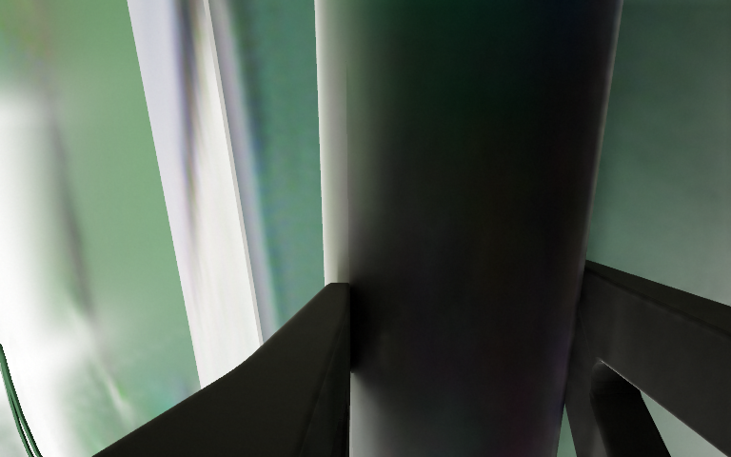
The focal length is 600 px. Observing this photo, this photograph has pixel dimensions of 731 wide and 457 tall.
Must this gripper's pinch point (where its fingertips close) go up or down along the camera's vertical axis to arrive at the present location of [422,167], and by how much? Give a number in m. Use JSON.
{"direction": "up", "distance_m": 0.018}

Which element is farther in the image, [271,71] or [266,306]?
[266,306]

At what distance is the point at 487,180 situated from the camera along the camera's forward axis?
6.2 centimetres

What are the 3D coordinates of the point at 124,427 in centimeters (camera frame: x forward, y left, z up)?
(26.3, 10.5, -8.6)

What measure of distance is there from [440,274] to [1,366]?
0.303m

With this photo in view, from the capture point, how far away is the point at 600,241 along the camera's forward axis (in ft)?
0.386

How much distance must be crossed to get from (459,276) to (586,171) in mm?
18

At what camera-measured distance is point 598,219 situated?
0.117 meters

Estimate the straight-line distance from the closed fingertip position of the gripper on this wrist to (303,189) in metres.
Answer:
0.080

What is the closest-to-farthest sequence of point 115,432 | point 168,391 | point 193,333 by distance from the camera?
point 193,333 < point 168,391 < point 115,432

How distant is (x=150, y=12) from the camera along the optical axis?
0.166 metres

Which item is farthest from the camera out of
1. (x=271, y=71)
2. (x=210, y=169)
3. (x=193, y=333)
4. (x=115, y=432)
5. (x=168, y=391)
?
(x=115, y=432)

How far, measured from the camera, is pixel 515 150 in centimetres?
6.1

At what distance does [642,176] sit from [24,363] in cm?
30.2

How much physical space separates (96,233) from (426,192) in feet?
0.640

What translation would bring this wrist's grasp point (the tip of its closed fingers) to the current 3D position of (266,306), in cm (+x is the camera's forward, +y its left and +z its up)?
(9.3, 4.1, -1.1)

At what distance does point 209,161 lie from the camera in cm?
17.1

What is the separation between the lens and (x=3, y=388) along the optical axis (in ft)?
1.072

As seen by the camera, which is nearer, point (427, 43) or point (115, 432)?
point (427, 43)

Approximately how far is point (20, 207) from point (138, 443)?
0.842 feet

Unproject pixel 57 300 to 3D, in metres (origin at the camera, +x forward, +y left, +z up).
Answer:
(0.262, 0.133, -0.031)

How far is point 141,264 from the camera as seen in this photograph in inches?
8.58

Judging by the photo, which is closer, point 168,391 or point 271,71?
point 271,71

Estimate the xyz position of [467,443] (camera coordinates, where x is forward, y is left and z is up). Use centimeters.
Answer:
(7.5, -1.3, -2.7)

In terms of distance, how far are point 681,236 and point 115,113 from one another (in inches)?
6.72

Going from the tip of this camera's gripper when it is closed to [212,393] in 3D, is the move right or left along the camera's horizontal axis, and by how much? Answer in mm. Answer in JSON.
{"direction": "left", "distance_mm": 23}

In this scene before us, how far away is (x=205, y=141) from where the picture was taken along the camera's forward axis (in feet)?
0.556
